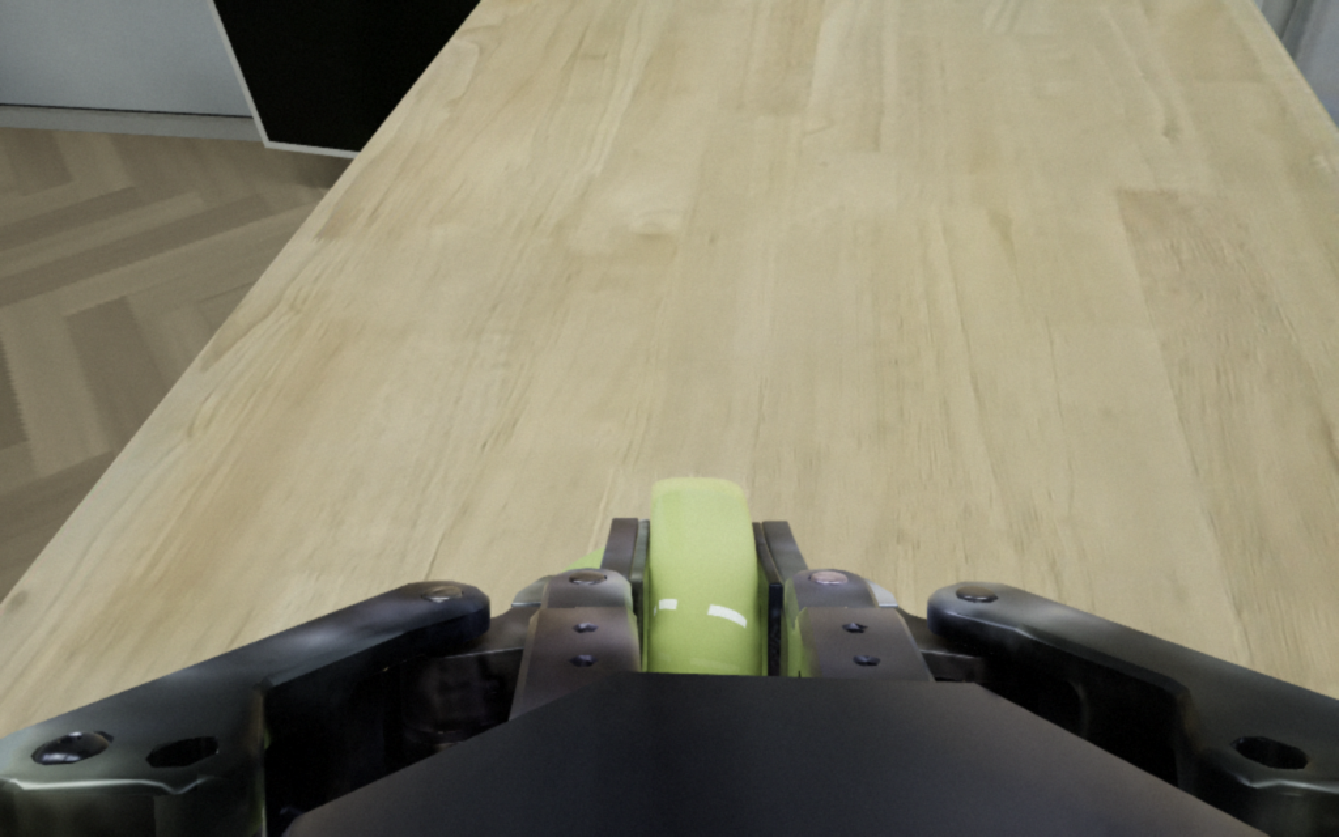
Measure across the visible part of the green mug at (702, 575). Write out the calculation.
True size ≈ 1.7 cm
Opposite edges: (648, 574), (758, 577)
Size in the image = √((758 - 648)² + (577 - 574)²) = 110 px
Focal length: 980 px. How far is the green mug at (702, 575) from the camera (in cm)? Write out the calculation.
Depth = focal length · true size / size in the image = 980 · 1.7 / 110 = 15.1 cm
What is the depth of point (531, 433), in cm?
37.0
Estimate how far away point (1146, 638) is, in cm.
11.3
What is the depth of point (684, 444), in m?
0.362
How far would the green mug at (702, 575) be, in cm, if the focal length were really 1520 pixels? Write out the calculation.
Depth = focal length · true size / size in the image = 1520 · 1.7 / 110 = 23.5 cm
